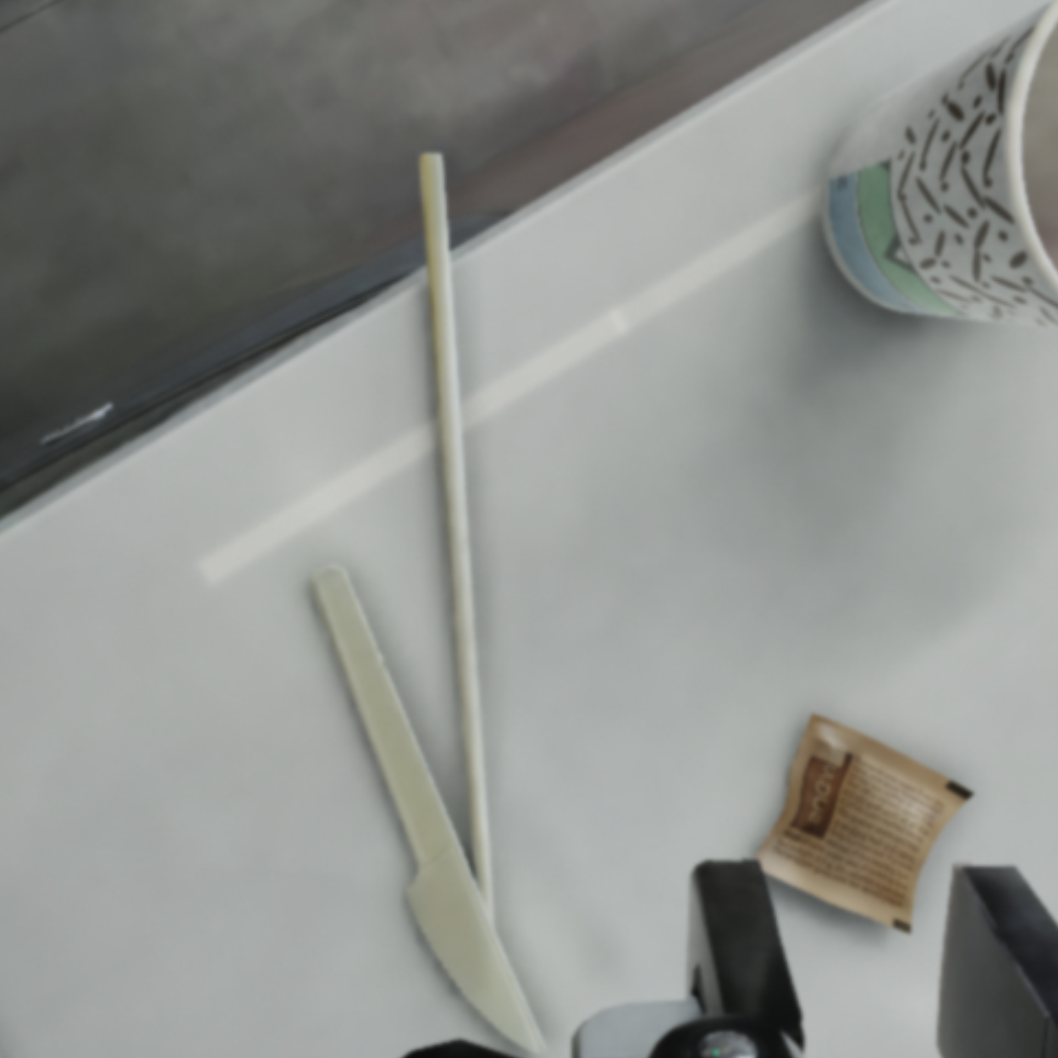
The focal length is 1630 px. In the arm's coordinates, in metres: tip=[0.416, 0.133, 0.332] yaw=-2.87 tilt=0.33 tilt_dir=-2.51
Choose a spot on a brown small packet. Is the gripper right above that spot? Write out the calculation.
Brown small packet: pixel (828, 821)
Where the gripper would land: (346, 615)
Gap right in the picture: about 0.141 m
Gap up in the picture: about -0.062 m
Picture right, in the arm's axes = (cos(yaw), sin(yaw)) = (cos(-2.87), sin(-2.87)) = (-0.963, -0.268)
Picture up, in the arm's axes = (-sin(yaw), cos(yaw)) = (0.268, -0.963)
Move = gap right * picture right + gap up * picture up = 0.141 * (-0.963, -0.268) + (-0.062) * (0.268, -0.963) = (-0.152, 0.022) m
Goal = tip + move = (0.416, 0.133) + (-0.152, 0.022) = (0.264, 0.155) m
Length of the move = sqrt((-0.152)^2 + 0.022^2) = 0.154 m
Lined up (within 0.02 m)? 0.154 >= 0.02, so no
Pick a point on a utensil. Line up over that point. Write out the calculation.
Utensil: pixel (485, 968)
Where the gripper would land: (346, 615)
Gap right in the picture: about 0.038 m
Gap up in the picture: about -0.097 m
Picture right, in the arm's axes = (cos(yaw), sin(yaw)) = (cos(-2.87), sin(-2.87)) = (-0.963, -0.268)
Picture up, in the arm's axes = (-sin(yaw), cos(yaw)) = (0.268, -0.963)
Move = gap right * picture right + gap up * picture up = 0.038 * (-0.963, -0.268) + (-0.097) * (0.268, -0.963) = (-0.063, 0.083) m
Goal = tip + move = (0.416, 0.133) + (-0.063, 0.083) = (0.353, 0.216) m
Length of the move = sqrt((-0.063)^2 + 0.083^2) = 0.104 m
Lined up before the move (within 0.02 m)? 0.104 >= 0.02, so no
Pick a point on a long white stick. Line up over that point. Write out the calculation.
Long white stick: pixel (434, 221)
Where the gripper would land: (346, 615)
Gap right in the picture: about 0.020 m
Gap up in the picture: about 0.099 m
Picture right, in the arm's axes = (cos(yaw), sin(yaw)) = (cos(-2.87), sin(-2.87)) = (-0.963, -0.268)
Picture up, in the arm's axes = (-sin(yaw), cos(yaw)) = (0.268, -0.963)
Move = gap right * picture right + gap up * picture up = 0.020 * (-0.963, -0.268) + 0.099 * (0.268, -0.963) = (0.007, -0.101) m
Goal = tip + move = (0.416, 0.133) + (0.007, -0.101) = (0.423, 0.032) m
Length of the move = sqrt(0.007^2 + (-0.101)^2) = 0.101 m
Lined up before the move (within 0.02 m)? 0.101 >= 0.02, so no
